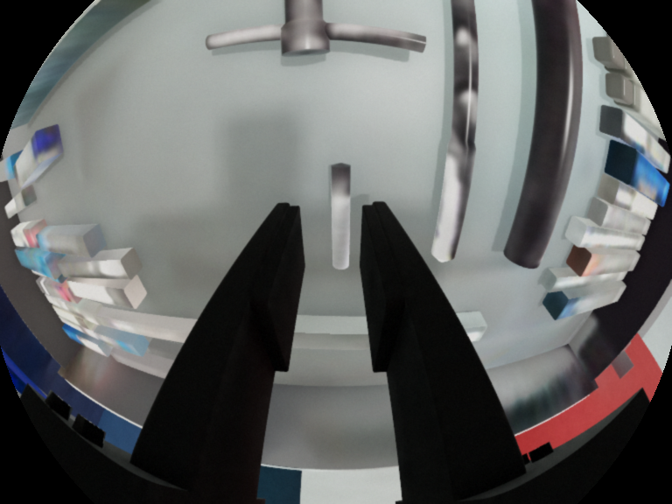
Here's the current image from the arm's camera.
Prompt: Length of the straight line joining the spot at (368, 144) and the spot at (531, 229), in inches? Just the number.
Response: 2.8

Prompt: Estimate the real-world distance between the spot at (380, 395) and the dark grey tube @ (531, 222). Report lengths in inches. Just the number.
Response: 5.8

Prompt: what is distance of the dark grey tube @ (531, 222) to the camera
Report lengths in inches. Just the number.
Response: 2.8

